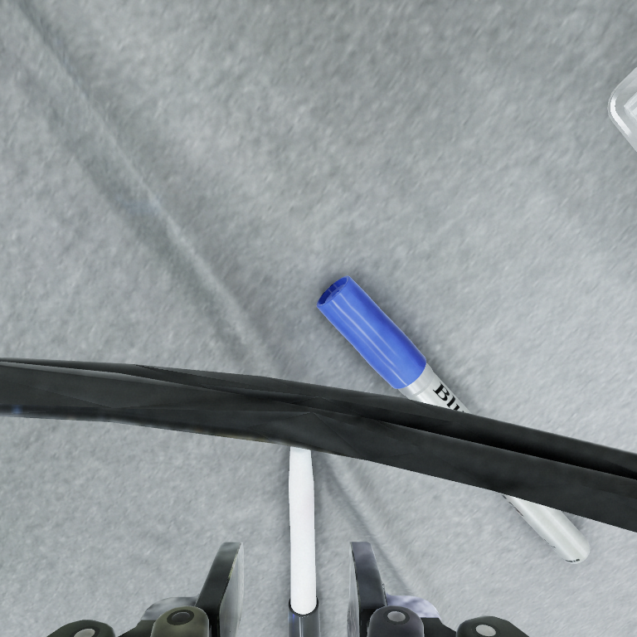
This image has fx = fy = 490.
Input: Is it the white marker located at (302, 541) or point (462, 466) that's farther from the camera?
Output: white marker located at (302, 541)
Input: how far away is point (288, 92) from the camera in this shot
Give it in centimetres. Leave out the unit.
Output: 15.7
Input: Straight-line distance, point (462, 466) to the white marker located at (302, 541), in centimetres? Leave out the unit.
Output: 18.1
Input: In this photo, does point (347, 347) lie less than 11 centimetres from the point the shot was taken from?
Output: No.
